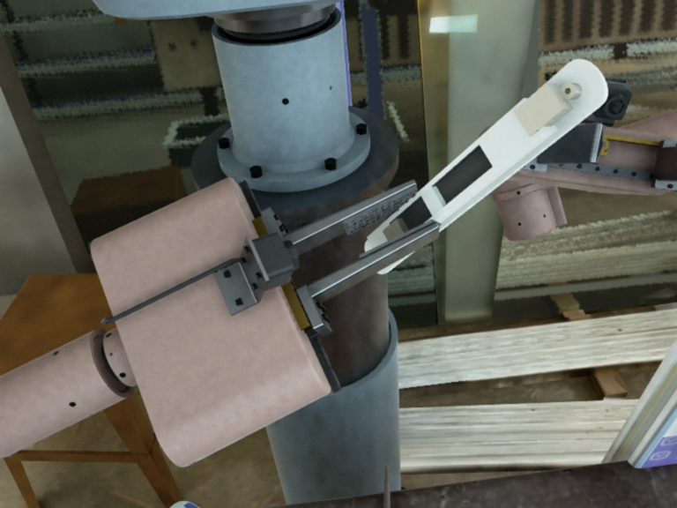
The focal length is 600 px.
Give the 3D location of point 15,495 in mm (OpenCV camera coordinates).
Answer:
(-783, 584, 1447)

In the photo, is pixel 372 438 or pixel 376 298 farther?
pixel 372 438

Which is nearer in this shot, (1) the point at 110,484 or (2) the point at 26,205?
(1) the point at 110,484

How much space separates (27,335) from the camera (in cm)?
121.3

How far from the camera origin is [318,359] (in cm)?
36.1

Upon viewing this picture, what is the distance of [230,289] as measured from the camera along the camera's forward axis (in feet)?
1.12

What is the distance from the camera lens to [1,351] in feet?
3.89

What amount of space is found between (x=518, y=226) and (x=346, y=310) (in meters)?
0.26

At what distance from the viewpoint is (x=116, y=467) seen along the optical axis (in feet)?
4.86

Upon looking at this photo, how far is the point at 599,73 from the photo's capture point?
0.29 meters

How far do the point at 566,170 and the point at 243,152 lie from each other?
265mm

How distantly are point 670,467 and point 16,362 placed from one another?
3.687 ft

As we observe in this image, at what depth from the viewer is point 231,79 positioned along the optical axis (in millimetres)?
454

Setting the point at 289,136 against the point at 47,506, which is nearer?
the point at 289,136

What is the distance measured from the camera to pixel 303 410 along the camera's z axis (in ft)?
2.11

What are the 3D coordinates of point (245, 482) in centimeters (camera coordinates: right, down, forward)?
(-22.2, 54.6, 142.5)

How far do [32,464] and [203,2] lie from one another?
1.50m

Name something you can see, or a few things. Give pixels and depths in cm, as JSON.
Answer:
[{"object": "white window lock", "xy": [576, 100], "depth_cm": 29.8}]
